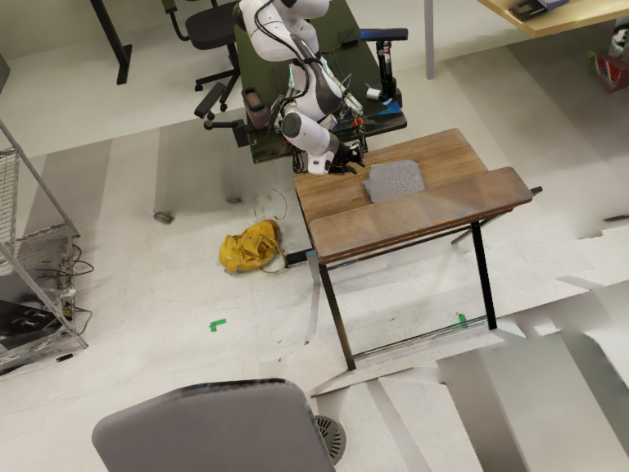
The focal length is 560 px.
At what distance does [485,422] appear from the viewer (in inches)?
78.47

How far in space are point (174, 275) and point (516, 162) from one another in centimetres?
182.7

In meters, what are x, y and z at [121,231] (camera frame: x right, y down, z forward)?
(-1.048, -0.024, 3.038)

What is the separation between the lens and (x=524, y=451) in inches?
74.95

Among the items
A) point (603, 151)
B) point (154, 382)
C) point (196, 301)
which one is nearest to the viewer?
point (154, 382)

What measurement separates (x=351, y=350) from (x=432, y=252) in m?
0.617

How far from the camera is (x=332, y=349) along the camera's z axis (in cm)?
230.6

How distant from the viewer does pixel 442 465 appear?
75.44 inches

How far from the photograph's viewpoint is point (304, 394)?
3.793 ft

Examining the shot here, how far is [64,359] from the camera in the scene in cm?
250.3

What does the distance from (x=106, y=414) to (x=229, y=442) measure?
4.080ft

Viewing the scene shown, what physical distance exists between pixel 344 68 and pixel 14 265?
5.109 ft

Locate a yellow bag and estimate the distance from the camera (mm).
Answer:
[250,252], 2615 mm

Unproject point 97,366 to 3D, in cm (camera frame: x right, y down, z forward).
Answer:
(-95.2, 57.2, 244.9)

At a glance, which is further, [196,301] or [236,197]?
[236,197]

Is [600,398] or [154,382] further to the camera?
[154,382]

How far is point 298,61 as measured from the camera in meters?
2.160

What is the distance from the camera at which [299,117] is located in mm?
1533
